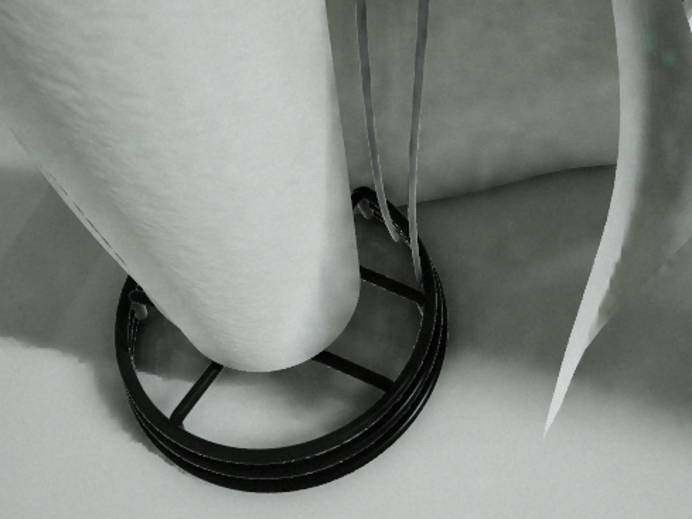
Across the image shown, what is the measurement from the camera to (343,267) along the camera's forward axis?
21.7 cm

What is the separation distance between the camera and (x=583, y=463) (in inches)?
10.17

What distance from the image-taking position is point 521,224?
325mm

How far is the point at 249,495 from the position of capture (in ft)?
0.863

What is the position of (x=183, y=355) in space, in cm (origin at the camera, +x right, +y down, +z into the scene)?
(-8.4, 5.0, 30.0)

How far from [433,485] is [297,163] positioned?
17.6 cm

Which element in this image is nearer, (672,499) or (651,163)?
(651,163)

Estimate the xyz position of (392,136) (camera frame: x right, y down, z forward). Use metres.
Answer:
(0.022, -0.057, 0.267)

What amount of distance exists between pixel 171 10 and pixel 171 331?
232 mm

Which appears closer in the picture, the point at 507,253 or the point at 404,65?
the point at 404,65

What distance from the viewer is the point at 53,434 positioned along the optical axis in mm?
284

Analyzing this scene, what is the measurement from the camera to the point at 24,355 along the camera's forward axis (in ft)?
1.007

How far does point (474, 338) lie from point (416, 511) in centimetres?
8.8

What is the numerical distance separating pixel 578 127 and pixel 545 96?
0.155 feet

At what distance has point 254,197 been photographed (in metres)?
0.147

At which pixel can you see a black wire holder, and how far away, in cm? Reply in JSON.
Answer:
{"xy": [238, 464], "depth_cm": 25.2}

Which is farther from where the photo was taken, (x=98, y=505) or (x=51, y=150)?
(x=98, y=505)

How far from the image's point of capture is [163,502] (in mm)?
264
